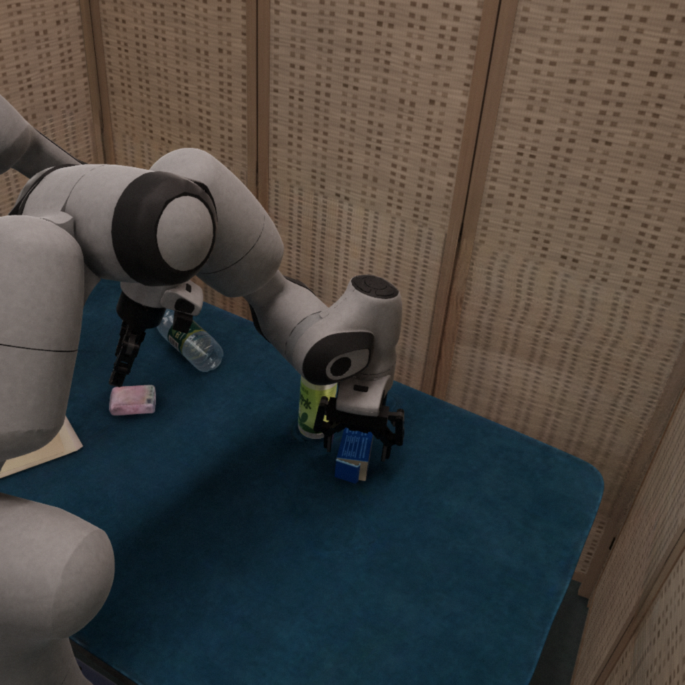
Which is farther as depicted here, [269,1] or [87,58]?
[87,58]

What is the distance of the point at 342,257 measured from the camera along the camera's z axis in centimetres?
167.1

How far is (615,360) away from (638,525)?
34.7cm

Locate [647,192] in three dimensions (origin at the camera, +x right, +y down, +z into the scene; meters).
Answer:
(0.547, -0.268, 1.309)

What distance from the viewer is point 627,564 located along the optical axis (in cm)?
147.3

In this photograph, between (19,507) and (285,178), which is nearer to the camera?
(19,507)

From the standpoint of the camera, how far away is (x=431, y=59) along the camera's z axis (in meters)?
1.336

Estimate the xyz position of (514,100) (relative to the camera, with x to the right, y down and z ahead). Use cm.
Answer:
(30.8, -43.3, 130.7)

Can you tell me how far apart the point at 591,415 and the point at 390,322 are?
77.9 cm

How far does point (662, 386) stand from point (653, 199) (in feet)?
1.345

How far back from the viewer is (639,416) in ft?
5.132

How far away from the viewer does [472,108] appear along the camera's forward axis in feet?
4.399

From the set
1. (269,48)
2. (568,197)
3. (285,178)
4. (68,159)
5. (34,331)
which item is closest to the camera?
(34,331)

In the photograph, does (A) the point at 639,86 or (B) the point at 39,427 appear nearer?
(B) the point at 39,427

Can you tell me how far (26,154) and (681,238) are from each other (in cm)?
110.2

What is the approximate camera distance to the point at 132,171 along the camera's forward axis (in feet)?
2.169

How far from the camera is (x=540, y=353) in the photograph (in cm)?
157.2

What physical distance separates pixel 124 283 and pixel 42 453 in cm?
31.9

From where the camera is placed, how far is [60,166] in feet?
2.366

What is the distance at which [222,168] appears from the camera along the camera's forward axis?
0.763 meters

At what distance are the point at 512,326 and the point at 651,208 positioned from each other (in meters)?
0.374

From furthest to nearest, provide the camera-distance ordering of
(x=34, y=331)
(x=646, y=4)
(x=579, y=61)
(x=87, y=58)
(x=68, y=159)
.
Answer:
(x=87, y=58), (x=579, y=61), (x=646, y=4), (x=68, y=159), (x=34, y=331)

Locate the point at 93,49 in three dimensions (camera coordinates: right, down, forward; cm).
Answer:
(-59.8, -70.3, 175.3)
